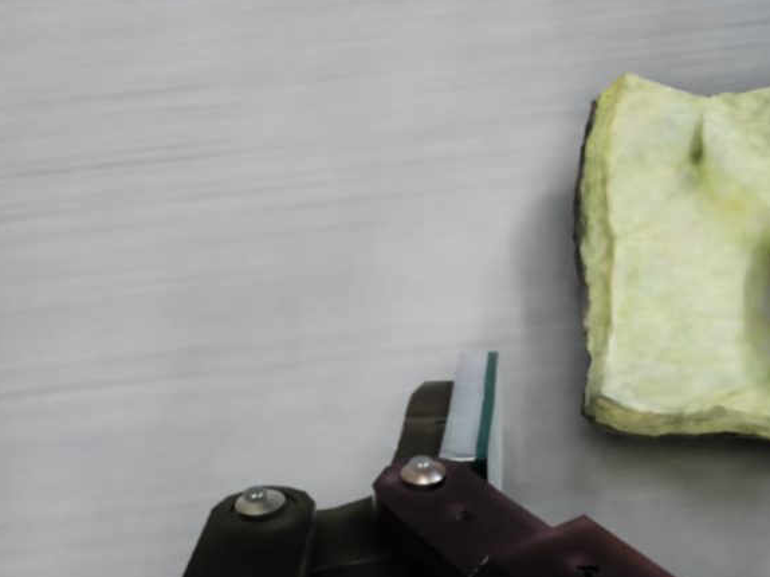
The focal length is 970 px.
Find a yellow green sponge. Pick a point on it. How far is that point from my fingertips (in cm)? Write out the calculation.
Where the fingertips would meet: at (735, 376), depth: about 17.0 cm
Yellow green sponge: at (714, 311), depth: about 16.4 cm
Ahead = object depth - fingertip depth = 16.4 - 17.0 = -0.6 cm
Right of the fingertips: about -0.5 cm
Down from the fingertips: about -1.1 cm
Distance = sqrt(ahead^2 + right^2 + down^2) = sqrt((-0.6)^2 + (-0.5)^2 + (-1.1)^2) = 1.3 cm
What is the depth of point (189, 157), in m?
0.19
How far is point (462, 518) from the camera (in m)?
0.11
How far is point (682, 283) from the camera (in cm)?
16.5
